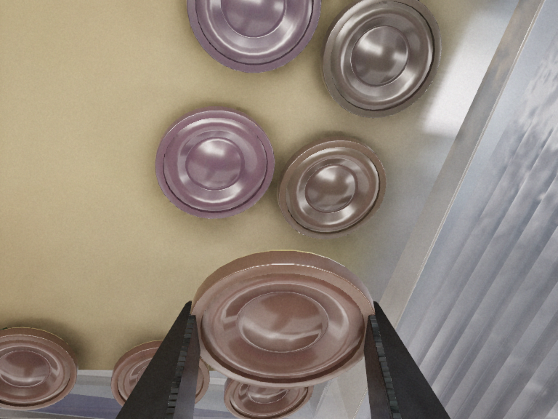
Q: Give the 3D distance separating point [142, 12] and point [349, 86].
A: Estimated: 2.2in.
Q: Determine the distance from point [131, 276] to point [43, 194].
A: Looks like 1.5in.
Q: Distance between point [405, 57] and point [285, 315] please
A: About 3.4in, straight-line.
Q: Need depth of point [310, 1] from the camera.
A: 5.3in or so.
